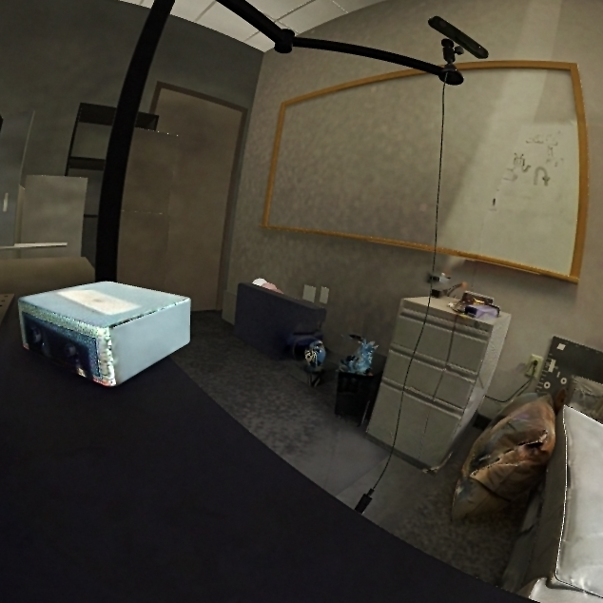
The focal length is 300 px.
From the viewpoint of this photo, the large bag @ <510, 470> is 72.2 cm away.
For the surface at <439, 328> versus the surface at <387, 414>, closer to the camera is the surface at <439, 328>.
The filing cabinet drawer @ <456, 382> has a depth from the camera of 100.0 cm.
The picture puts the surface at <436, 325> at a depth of 106.5 cm.
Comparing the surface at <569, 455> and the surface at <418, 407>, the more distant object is the surface at <418, 407>.
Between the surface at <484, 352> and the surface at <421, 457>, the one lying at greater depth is the surface at <421, 457>.
